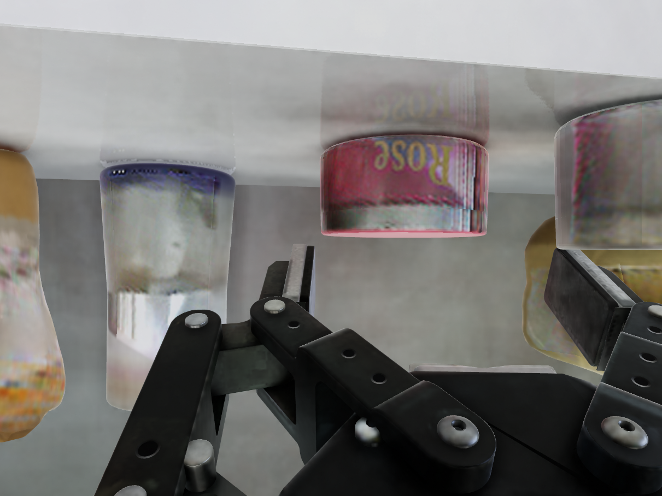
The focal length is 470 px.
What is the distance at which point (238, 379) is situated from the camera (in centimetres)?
11.7

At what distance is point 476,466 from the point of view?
0.224ft

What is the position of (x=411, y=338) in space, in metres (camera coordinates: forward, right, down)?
(0.309, 0.053, 0.059)

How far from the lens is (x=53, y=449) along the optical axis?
27.1 centimetres

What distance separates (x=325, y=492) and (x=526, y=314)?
0.17m

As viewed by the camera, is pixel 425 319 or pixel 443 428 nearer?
pixel 443 428

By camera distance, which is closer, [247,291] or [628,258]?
[628,258]

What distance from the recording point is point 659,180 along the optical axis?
0.393 feet

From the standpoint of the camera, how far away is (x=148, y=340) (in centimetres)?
21.6

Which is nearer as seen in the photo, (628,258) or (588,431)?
(588,431)

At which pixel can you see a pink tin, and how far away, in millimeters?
(381, 160), 159 millimeters

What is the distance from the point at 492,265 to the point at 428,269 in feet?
0.15

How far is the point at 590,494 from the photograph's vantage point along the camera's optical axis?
73mm

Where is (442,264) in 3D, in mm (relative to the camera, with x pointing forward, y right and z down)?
(313, 74, 11)

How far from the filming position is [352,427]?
8.6cm

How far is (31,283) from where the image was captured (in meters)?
0.18

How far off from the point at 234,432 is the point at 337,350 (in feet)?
0.73

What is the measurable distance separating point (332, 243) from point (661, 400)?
0.743 feet
